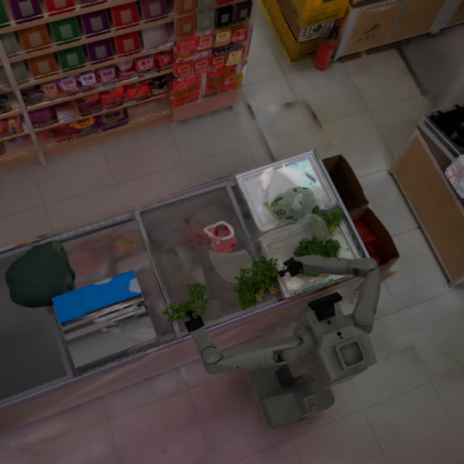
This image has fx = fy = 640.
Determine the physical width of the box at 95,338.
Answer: 0.52 metres
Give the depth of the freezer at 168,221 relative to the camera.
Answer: 4.35 metres
